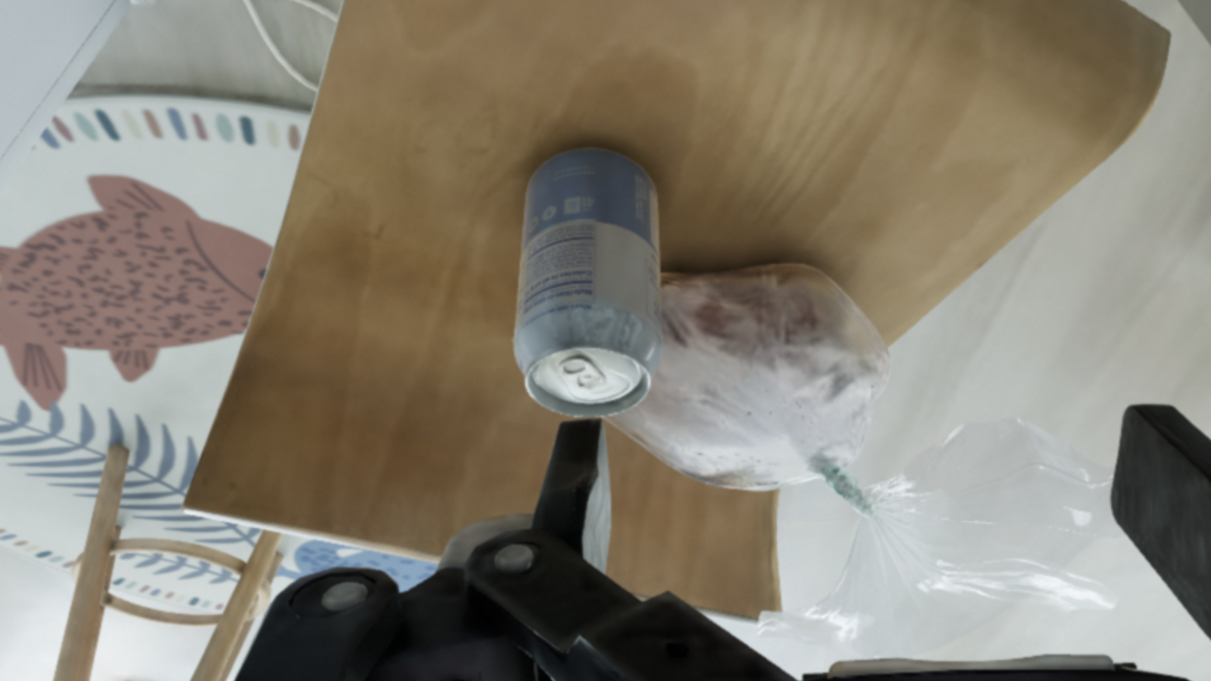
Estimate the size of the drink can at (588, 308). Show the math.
Actual size ~ 12.8 cm
Opposite edges: (588, 147), (588, 416)
Size in the image = 416 - 147 = 269 px
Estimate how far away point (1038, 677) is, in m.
0.093
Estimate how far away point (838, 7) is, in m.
0.394
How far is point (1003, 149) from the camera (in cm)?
45.7
